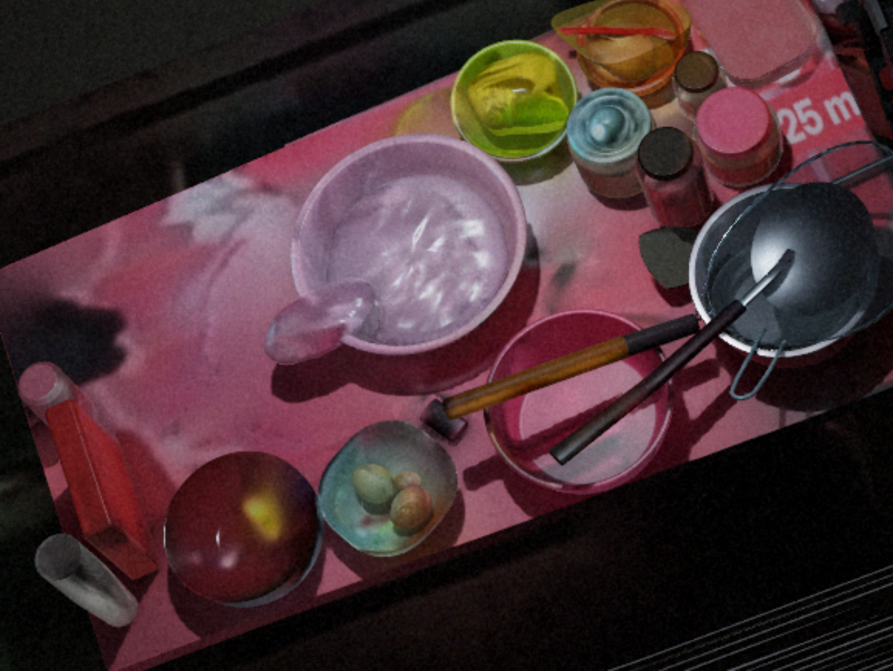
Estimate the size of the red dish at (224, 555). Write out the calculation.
Physical size: about 17.9 cm
Edges: (163, 527), (316, 527)
Apparent size = 316 - 163 = 153 px
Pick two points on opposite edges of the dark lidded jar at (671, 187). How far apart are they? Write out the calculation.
Physical size: about 7.7 cm
Edges: (644, 196), (708, 177)
Apparent size = sqrt((708 - 644)^2 + (196 - 177)^2) = 67 px
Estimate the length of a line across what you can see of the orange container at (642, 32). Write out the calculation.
Physical size: about 14.0 cm
Edges: (578, 52), (690, 18)
Apparent size = sqrt((690 - 578)^2 + (52 - 18)^2) = 117 px
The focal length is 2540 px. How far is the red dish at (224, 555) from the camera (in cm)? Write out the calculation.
Depth = focal length * physical size / apparent size = 2540 * 17.9 / 153 = 297.2 cm
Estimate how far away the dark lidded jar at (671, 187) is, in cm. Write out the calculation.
Depth = focal length * physical size / apparent size = 2540 * 7.7 / 67 = 291.9 cm
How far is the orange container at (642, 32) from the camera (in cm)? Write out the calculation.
Depth = focal length * physical size / apparent size = 2540 * 14.0 / 117 = 303.9 cm
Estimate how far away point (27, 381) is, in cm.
292.8
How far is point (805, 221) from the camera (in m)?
2.83
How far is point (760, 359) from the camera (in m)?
2.83
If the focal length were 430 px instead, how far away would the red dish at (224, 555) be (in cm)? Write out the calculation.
Depth = focal length * physical size / apparent size = 430 * 17.9 / 153 = 50.3 cm
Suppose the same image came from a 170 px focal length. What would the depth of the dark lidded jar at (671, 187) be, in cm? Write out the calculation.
Depth = focal length * physical size / apparent size = 170 * 7.7 / 67 = 19.5 cm
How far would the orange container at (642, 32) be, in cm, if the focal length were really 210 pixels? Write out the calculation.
Depth = focal length * physical size / apparent size = 210 * 14.0 / 117 = 25.1 cm
